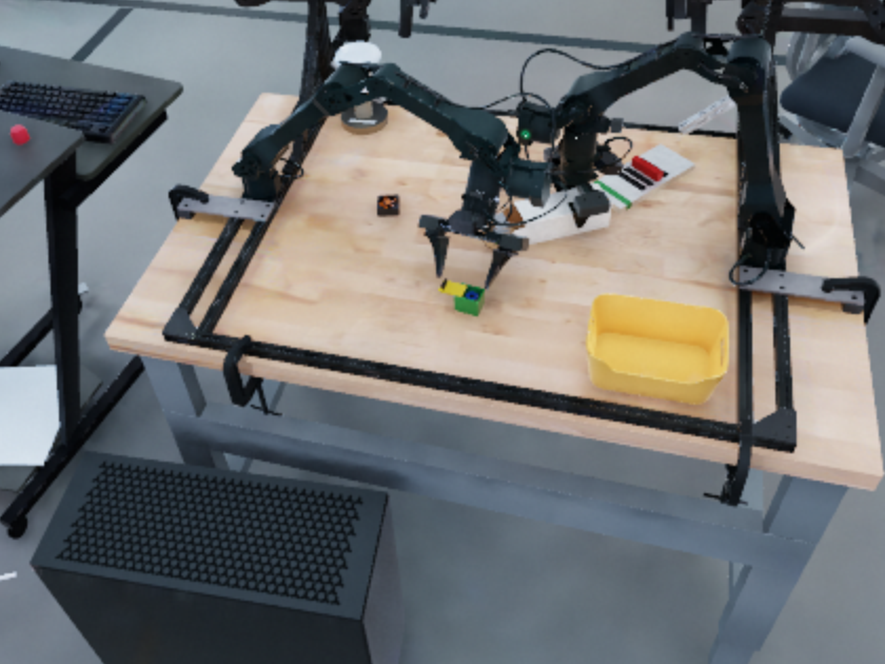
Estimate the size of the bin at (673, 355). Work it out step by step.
Real size ~ 20.5 cm
Edges: (585, 338), (729, 360)
Apparent size = sqrt((729 - 585)**2 + (360 - 338)**2) = 146 px
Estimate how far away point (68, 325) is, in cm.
201.4
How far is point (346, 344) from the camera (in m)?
1.458
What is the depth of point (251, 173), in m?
1.645
